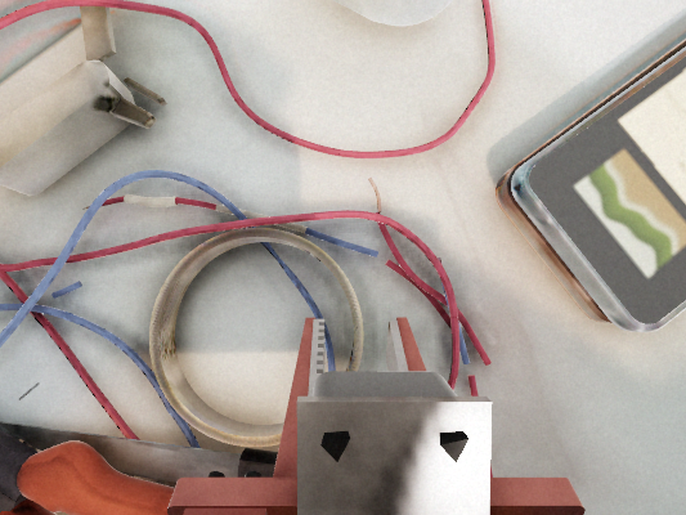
Checking: how far is the red wire at [391, 245] from my camera right now?
a) 0.18 m
b) 0.12 m
a)
What depth does the camera see the tape roll at [165, 371] at?
a) 0.16 m
b) 0.03 m
c) 0.07 m
d) 0.35 m
a)
I'd like the distance from the camera to point [140, 358].
a) 0.25 m
b) 0.17 m
b)
How far back from the lens is the pale elongated fitting at [107, 103]?
a) 0.55 m
b) 0.30 m
c) 0.17 m
c)
